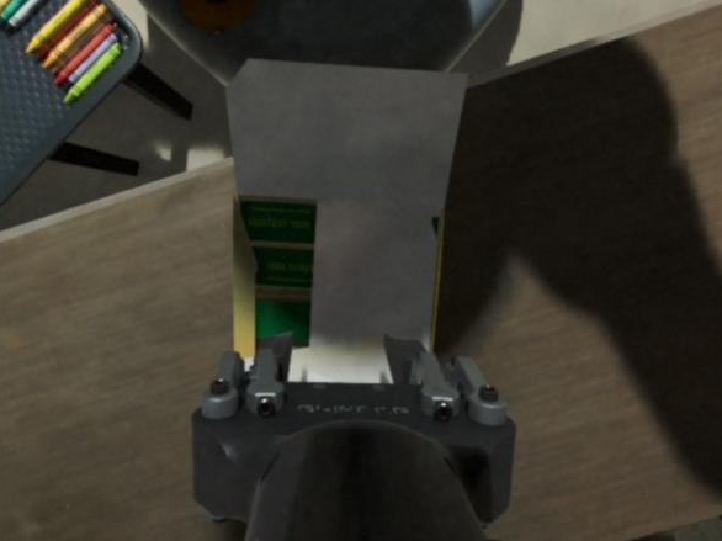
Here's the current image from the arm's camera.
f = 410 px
Input: How far should I advance the hand so its fingertips are level with pixel 277,63? No need to be exact.
Output: 2 centimetres.
Input: To get my fingers lined up with the plastic tray at 42,150, which way and how far do I move sideways?
[1] 30 centimetres right [2] 30 centimetres left
Output: [2]
Input: Determine the lateral and vertical displacement of the end effector required to align it with pixel 397,261 in the gripper's own frame.
[1] 4 centimetres right and 4 centimetres up [2] 4 centimetres right and 4 centimetres down [3] 4 centimetres left and 4 centimetres down [4] 4 centimetres left and 4 centimetres up
Output: [1]
Input: fingertips to pixel 407,126 under 8 centimetres?
[1] No [2] Yes
Output: [1]
Input: How far vertically does the plastic tray at 42,150 sit from the gripper's forward line, in the gripper's own frame?
[1] 14 centimetres up [2] 14 centimetres down
Output: [1]
Input: camera image wise should i go up or down to be aiming at pixel 277,63
[1] down [2] up
Output: [2]
Input: What's the lateral misalignment of pixel 277,63 relative to the jaws?
[1] 3 centimetres left [2] 3 centimetres right
Output: [1]
